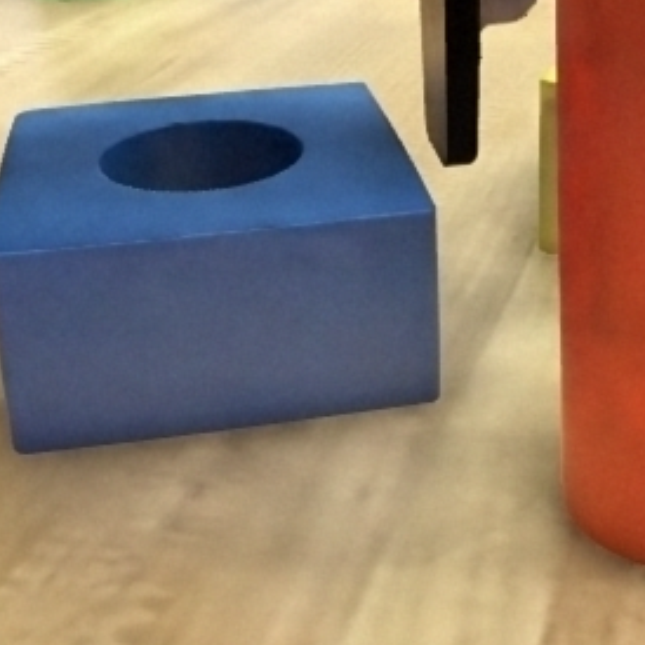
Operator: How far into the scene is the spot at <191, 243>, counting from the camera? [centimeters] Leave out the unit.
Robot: 22
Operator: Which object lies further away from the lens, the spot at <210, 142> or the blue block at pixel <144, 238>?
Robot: spot at <210, 142>
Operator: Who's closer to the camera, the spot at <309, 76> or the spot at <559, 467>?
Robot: spot at <559, 467>
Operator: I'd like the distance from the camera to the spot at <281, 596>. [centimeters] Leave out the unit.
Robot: 20
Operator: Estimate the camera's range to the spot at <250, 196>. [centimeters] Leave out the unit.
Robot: 24
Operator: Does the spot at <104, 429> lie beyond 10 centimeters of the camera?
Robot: yes
